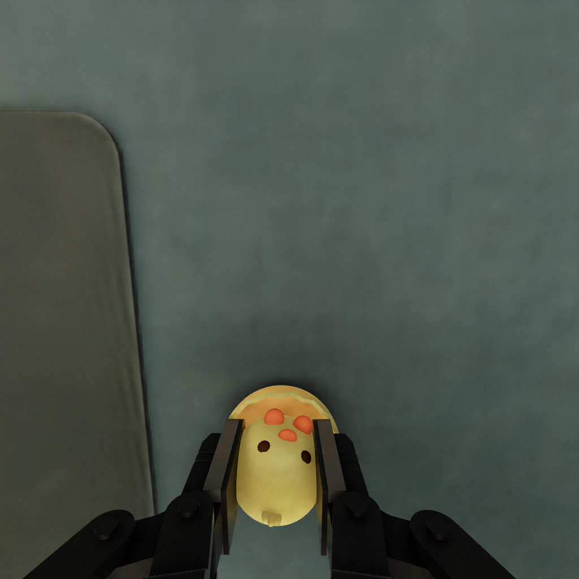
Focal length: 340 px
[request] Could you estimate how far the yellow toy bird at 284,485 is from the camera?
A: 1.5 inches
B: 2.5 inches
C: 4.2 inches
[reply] C
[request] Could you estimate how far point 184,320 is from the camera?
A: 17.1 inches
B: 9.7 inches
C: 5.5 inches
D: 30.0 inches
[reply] C
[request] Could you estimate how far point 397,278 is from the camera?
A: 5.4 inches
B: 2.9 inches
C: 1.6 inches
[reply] A
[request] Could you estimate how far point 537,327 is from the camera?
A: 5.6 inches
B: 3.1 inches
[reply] A
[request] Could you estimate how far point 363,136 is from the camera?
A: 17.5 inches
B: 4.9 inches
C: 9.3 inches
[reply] B
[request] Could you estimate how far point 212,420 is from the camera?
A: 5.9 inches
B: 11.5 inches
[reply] A
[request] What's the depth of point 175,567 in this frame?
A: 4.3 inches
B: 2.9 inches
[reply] B
